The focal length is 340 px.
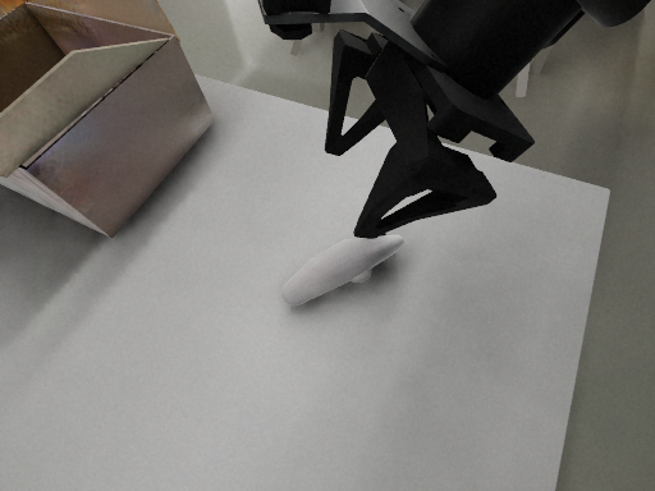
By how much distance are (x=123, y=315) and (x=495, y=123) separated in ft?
1.246

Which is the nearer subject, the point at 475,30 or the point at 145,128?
the point at 475,30

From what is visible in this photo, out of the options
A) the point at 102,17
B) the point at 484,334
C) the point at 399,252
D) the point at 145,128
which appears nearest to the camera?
the point at 484,334

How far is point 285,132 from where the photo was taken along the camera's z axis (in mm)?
473

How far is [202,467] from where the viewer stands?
0.939 feet

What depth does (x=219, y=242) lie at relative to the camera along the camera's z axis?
1.294 feet

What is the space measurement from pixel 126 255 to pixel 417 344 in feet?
1.108

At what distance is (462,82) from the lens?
0.153 meters

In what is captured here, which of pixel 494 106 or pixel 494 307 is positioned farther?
pixel 494 307

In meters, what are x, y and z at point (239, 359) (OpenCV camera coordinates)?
(-0.084, 0.109, 0.327)

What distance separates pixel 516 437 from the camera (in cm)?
27.5

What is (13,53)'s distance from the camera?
480 millimetres

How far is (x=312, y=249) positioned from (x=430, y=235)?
0.424ft

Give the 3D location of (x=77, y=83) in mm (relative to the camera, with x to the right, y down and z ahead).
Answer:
(-230, -149, 315)

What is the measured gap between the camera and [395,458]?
0.906 feet

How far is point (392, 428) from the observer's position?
287 mm

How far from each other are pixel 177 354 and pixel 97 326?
0.321ft

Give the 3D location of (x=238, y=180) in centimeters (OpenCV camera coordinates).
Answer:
(-11.4, -8.3, 43.8)

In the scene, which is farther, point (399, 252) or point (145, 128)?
point (145, 128)

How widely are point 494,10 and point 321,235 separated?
0.274 meters

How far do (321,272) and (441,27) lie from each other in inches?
8.30

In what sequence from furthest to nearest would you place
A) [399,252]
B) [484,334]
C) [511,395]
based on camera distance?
[399,252], [484,334], [511,395]

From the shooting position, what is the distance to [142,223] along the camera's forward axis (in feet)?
1.375
